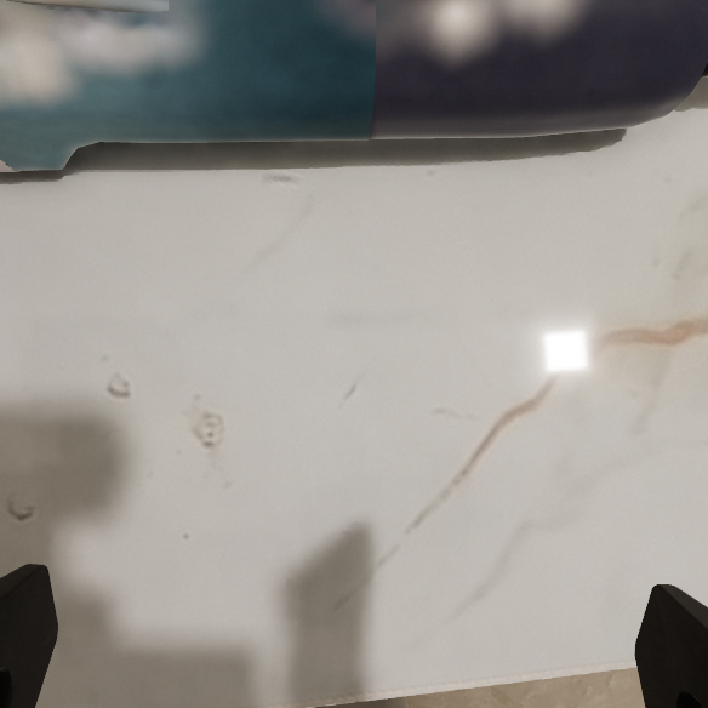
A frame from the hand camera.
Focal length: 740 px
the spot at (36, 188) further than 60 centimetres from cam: No.
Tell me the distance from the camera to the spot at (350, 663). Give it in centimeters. Looks like 23.2 centimetres.
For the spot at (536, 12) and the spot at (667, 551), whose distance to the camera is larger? The spot at (667, 551), I'd say.
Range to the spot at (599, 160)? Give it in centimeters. Roughly 24.0 centimetres from the viewpoint.
